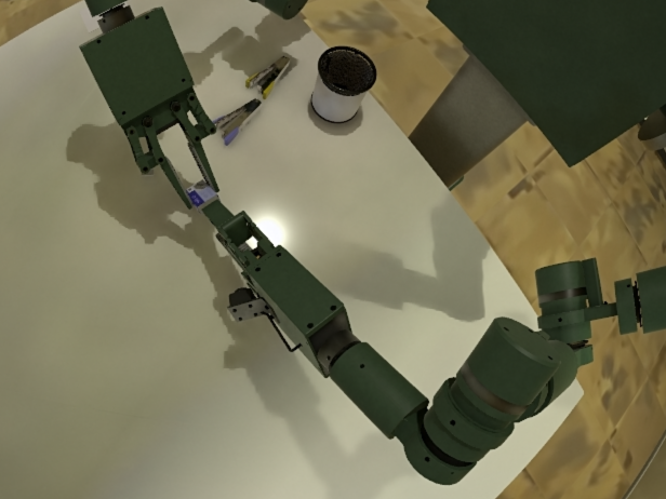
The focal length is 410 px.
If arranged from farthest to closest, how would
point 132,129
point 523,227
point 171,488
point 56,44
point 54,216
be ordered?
1. point 523,227
2. point 56,44
3. point 54,216
4. point 171,488
5. point 132,129

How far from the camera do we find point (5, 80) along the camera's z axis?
53.1cm

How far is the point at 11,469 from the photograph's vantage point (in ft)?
1.345

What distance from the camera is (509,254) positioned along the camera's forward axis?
186.7 centimetres

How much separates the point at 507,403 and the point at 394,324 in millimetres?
366

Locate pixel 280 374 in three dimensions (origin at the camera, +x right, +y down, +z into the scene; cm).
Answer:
(-7.0, 17.3, 53.9)

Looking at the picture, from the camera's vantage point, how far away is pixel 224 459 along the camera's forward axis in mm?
495

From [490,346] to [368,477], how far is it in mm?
403

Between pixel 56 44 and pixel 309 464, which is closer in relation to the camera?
pixel 309 464

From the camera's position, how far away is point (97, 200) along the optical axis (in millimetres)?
533

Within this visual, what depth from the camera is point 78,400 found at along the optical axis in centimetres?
46.6

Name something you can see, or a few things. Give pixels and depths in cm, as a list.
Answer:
- mesh bin [347, 84]: 65.3 cm

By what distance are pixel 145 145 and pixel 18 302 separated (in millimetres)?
318

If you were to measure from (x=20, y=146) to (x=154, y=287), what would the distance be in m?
0.349

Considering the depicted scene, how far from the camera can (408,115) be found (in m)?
1.926

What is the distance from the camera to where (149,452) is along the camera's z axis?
47.4 centimetres

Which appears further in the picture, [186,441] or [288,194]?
[288,194]

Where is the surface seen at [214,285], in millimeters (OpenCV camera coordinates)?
(-163, 52, 547)
